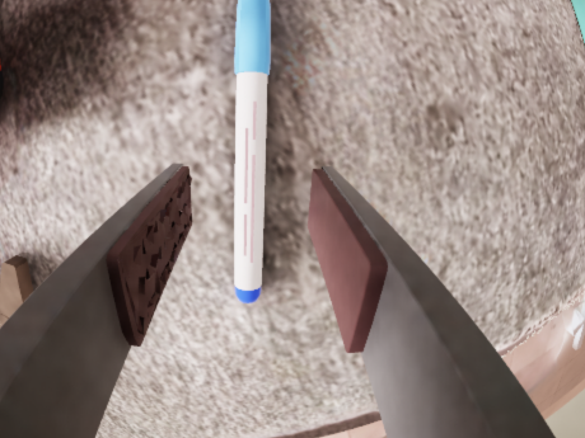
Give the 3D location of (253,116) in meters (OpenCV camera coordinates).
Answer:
(-0.013, -0.036, 0.107)

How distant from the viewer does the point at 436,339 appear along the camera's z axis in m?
0.030

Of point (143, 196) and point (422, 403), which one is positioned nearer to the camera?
point (422, 403)

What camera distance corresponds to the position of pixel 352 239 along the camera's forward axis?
0.053 m

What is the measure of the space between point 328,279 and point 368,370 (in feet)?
0.080

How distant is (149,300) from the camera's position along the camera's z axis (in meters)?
0.055

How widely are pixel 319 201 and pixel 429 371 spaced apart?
0.185 feet

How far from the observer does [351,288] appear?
0.053 m

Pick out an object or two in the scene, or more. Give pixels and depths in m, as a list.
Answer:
- white marker [247, 248]: 0.120 m

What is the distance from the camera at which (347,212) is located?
62 millimetres

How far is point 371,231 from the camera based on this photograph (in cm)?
5.3

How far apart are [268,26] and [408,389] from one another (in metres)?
0.116

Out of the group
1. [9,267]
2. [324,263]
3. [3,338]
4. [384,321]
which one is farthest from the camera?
[9,267]

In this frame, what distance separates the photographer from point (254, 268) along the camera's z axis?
0.123 m

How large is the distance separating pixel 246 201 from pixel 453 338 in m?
0.094

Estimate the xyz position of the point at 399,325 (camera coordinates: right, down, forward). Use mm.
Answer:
(15, 14, 40)

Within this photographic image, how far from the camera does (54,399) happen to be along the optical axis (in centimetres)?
2.4

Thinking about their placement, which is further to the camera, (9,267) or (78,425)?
(9,267)
